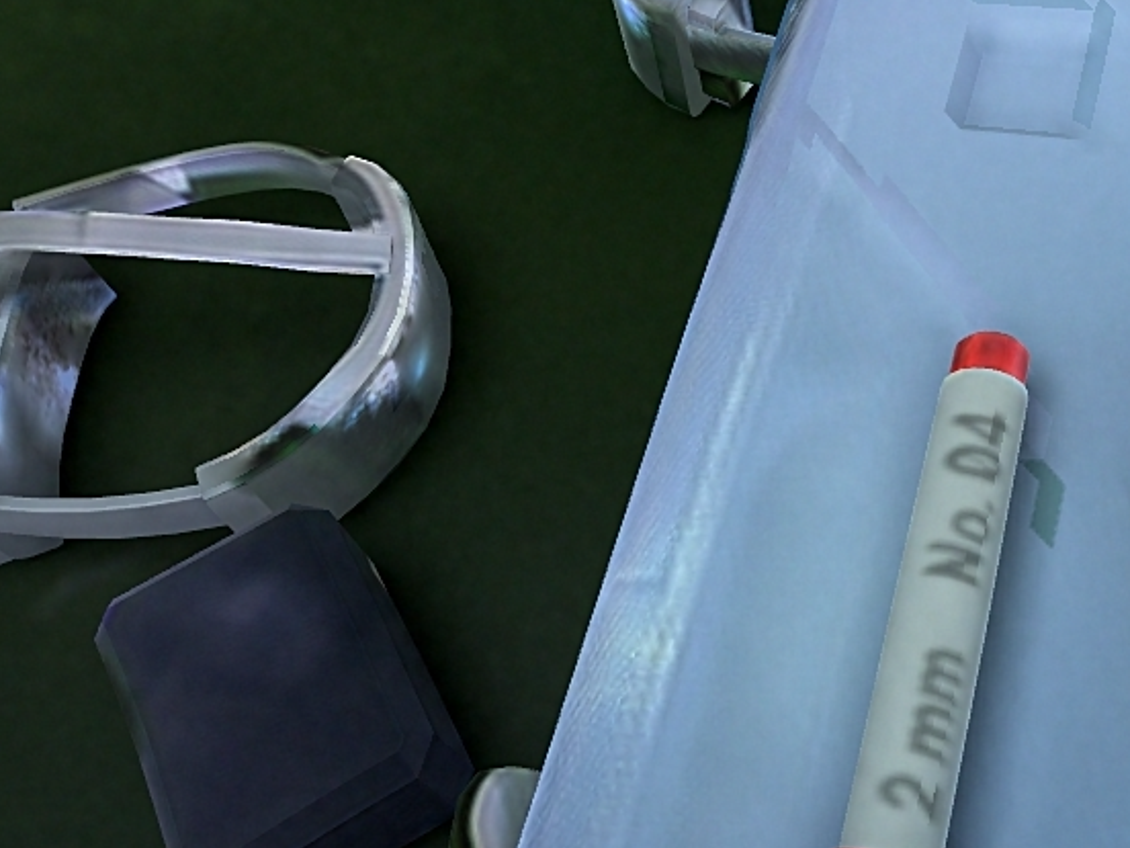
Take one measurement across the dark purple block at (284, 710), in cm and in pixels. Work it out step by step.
Physical size ≈ 12.5 cm
Endpoints: (147, 782), (413, 643)
Apparent size = √((413 − 147)² + (782 − 643)²) = 300 px
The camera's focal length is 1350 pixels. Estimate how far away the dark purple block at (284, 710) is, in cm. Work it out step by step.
Distance from the camera = focal length × physical size ÷ apparent size = 1350 × 12.5 ÷ 300 = 56.2 cm
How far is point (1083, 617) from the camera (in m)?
0.247
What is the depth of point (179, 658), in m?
0.582
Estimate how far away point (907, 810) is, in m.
0.220
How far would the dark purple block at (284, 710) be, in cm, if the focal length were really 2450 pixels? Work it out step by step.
Distance from the camera = focal length × physical size ÷ apparent size = 2450 × 12.5 ÷ 300 = 102.1 cm
